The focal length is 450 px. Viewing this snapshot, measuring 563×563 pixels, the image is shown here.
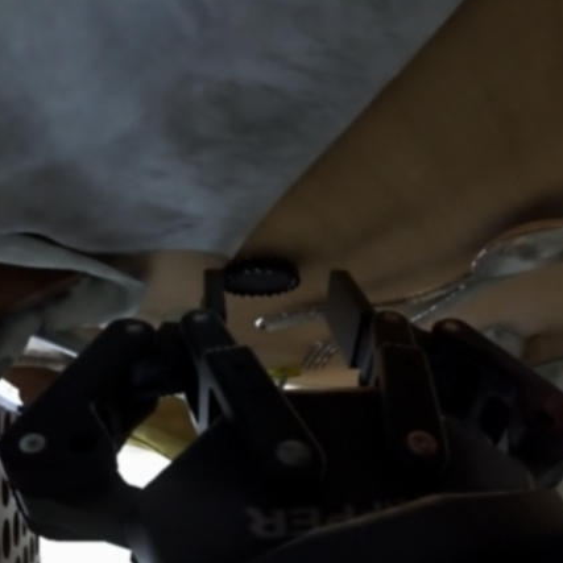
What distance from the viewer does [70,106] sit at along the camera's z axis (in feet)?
0.266

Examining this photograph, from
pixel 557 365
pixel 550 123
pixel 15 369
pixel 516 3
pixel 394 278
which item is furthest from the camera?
pixel 557 365

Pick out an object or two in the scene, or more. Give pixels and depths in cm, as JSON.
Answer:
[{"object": "dark disc", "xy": [278, 277], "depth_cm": 17.9}]

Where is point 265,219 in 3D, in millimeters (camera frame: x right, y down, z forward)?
(-5, -20, 143)

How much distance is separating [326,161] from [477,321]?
23.5cm

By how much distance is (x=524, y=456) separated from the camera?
0.093 metres

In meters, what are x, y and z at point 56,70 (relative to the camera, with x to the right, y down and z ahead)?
(-0.042, -0.040, 0.071)

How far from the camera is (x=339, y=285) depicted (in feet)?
0.531

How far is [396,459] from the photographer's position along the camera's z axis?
78mm

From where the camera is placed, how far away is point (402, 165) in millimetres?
119

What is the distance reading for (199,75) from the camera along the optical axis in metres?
0.080

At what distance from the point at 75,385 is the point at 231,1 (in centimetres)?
8.2

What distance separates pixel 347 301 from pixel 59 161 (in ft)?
0.329

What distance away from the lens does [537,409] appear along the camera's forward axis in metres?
0.096

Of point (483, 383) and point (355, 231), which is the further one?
point (355, 231)

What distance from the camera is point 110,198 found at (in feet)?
0.378

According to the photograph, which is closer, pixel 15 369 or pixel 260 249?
pixel 260 249

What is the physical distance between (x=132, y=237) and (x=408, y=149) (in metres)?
0.086
